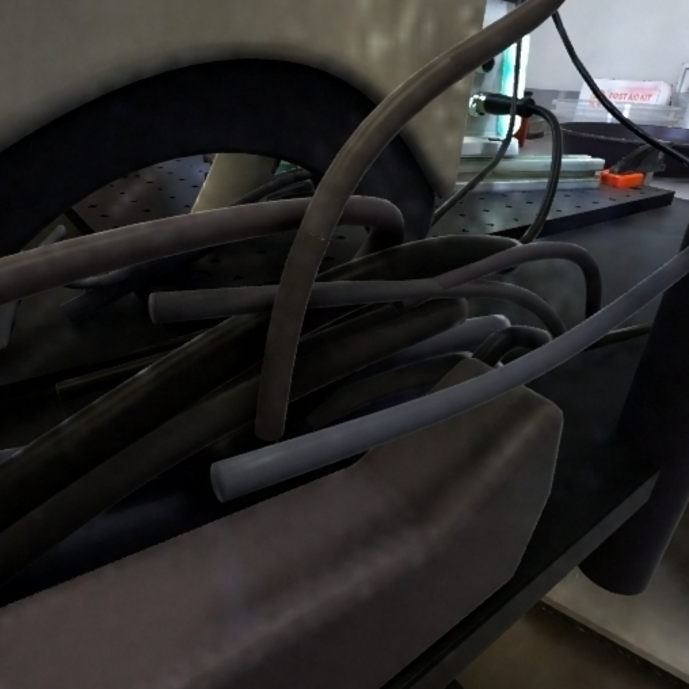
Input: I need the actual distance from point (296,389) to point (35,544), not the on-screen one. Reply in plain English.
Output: roughly 0.043 meters
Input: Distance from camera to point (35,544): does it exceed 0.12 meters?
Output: No.
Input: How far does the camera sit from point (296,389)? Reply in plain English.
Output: 0.091 meters or so.
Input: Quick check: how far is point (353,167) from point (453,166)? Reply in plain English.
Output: 0.103 meters
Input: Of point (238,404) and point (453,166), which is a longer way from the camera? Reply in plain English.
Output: Point (453,166) is further away.
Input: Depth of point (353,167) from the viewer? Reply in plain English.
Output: Its depth is about 0.072 meters.
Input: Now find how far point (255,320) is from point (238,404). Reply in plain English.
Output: It's about 0.014 meters.
